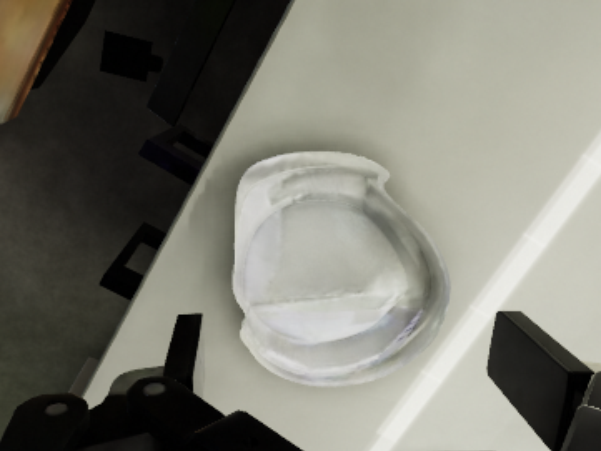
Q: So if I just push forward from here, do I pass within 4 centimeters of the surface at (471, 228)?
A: no
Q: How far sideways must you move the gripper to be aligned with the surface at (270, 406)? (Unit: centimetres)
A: left by 1.9 centimeters
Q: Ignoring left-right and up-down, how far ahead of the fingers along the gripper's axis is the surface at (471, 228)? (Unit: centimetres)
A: ~4.5 centimeters
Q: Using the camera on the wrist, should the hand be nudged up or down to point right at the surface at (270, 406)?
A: down
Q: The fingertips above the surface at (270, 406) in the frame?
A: yes
